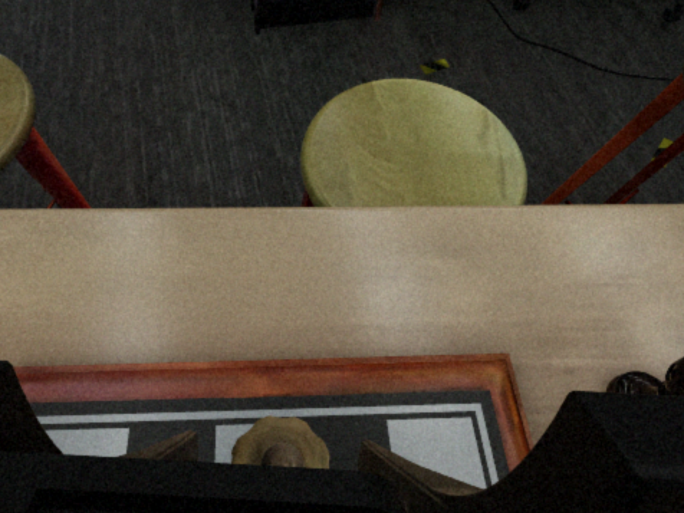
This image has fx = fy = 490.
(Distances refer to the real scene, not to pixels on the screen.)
Q1. How much is the distance from pixel (644, 160) to pixel (638, 325)?
A1. 165.4 centimeters

Q2. Depth estimate for pixel (628, 184), please.
A2. 142.3 centimeters

Q3. How far away does pixel (474, 339) sit from the point where this was shot?
A3. 28.6 centimeters

